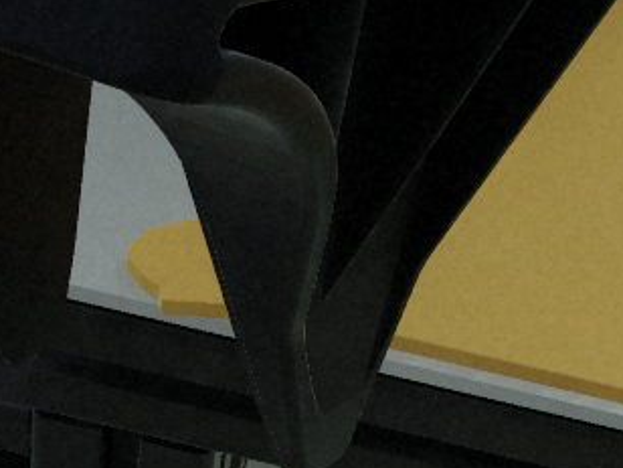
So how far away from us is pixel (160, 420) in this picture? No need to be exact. Approx. 0.41 meters.
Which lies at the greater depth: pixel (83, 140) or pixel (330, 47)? Pixel (83, 140).
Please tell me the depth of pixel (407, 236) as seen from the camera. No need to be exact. Approx. 0.23 meters.
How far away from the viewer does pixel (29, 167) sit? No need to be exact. Approx. 0.24 meters.
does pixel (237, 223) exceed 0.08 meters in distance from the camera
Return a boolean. True
